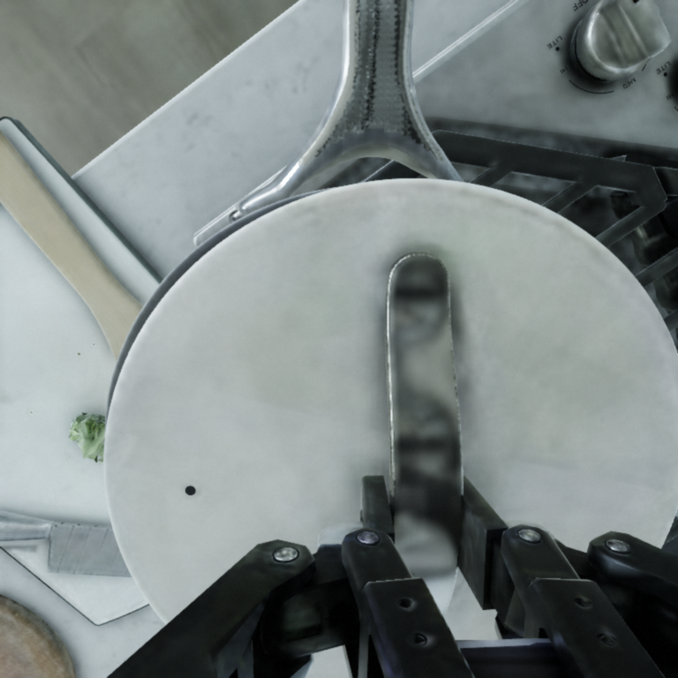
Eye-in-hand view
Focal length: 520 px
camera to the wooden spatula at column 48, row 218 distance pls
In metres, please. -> 0.306 m.
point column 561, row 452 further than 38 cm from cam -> No.
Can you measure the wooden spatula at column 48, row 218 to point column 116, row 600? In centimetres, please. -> 27.7 cm.
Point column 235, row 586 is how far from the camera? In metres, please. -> 0.102 m.
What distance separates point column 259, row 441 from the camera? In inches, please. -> 6.7 in.
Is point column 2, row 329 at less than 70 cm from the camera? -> Yes.
